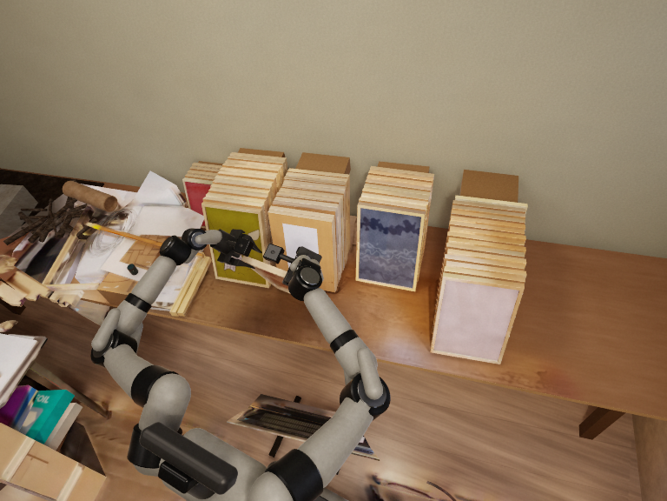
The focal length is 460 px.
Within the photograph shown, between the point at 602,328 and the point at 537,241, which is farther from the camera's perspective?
the point at 537,241

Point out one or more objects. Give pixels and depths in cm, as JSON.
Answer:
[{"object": "pink framed artwork", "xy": [471, 301], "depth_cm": 127.1}, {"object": "blue framed artwork", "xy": [392, 249], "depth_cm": 149.2}, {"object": "dark rectangular panel", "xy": [295, 423], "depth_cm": 165.0}]

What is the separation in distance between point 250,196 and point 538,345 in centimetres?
100.7

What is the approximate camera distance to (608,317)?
1.446 m

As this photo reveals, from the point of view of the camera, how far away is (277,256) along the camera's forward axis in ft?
3.897

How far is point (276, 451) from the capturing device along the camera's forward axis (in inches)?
80.17

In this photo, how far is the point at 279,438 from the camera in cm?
205.7

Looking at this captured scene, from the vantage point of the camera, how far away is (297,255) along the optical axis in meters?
1.220

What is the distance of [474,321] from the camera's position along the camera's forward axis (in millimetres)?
1311

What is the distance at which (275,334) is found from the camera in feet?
4.984

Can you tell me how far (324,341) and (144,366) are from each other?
62.5 cm

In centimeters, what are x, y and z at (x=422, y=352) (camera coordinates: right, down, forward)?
(27.5, 31.5, 143.3)

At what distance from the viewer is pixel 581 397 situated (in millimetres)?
1309

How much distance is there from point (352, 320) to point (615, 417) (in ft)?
3.535

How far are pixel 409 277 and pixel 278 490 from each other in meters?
0.920

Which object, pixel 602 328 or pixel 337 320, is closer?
pixel 337 320

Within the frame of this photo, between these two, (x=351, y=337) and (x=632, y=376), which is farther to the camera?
(x=632, y=376)

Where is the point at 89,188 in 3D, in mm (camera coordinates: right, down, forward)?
(-992, -252, 1885)
